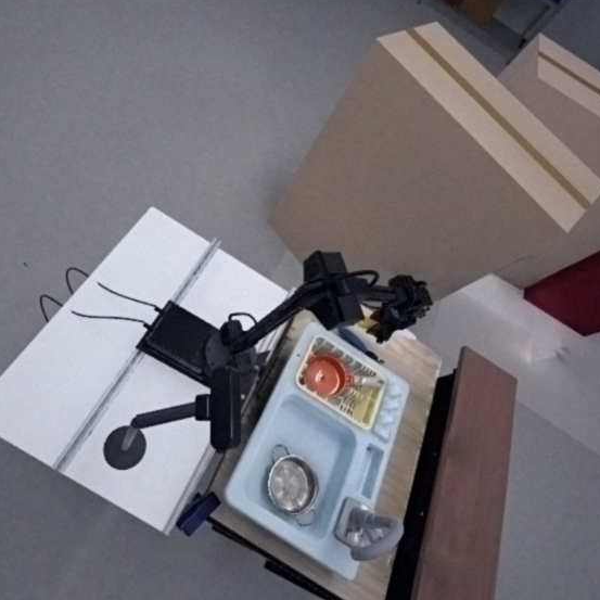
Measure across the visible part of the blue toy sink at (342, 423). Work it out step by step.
True size ≈ 38.9 cm
Opposite edges: (285, 541), (373, 360)
Apparent size = √((373 - 285)² + (541 - 360)²) = 201 px
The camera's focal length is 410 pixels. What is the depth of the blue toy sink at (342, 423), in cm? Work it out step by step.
Depth = focal length · true size / apparent size = 410 · 38.9 / 201 = 79.3 cm
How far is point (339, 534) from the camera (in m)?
0.71
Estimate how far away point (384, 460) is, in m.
0.80
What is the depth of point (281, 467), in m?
0.79
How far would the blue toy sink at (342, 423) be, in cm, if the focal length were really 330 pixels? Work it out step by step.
Depth = focal length · true size / apparent size = 330 · 38.9 / 201 = 63.9 cm
